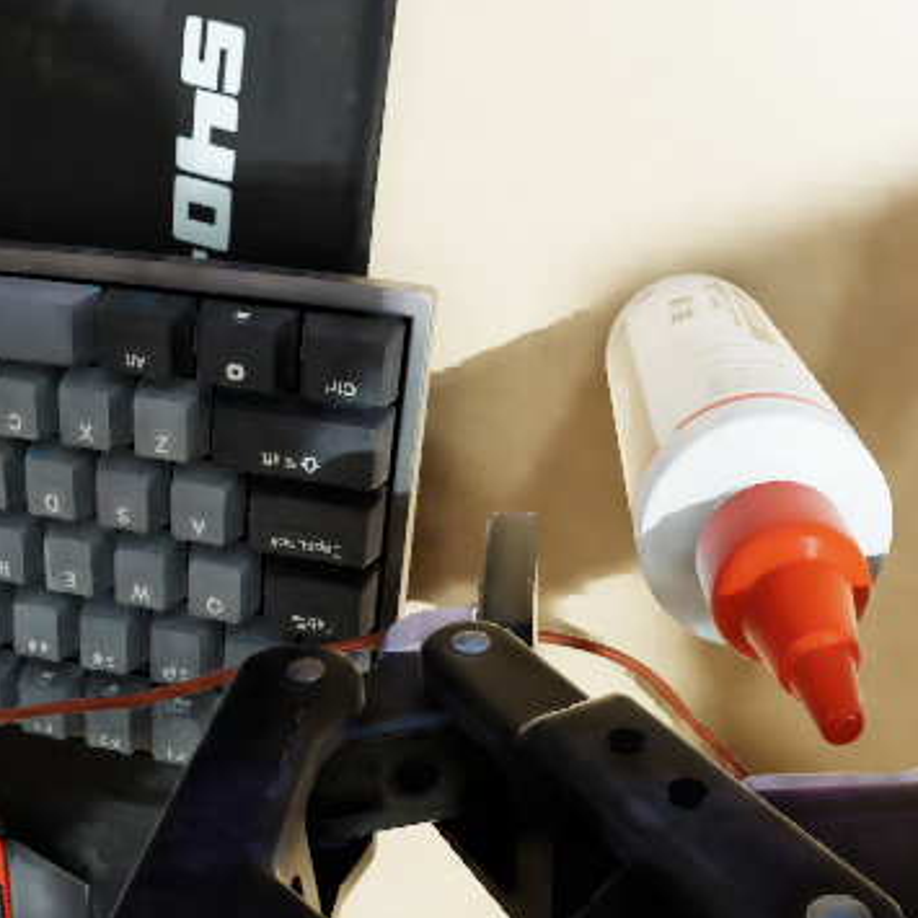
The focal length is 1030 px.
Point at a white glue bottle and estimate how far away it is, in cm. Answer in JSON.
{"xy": [733, 376], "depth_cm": 16.6}
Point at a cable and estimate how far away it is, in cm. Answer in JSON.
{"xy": [223, 673], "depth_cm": 22.2}
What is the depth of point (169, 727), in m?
0.244
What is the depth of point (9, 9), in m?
0.211
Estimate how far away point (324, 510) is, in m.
0.226
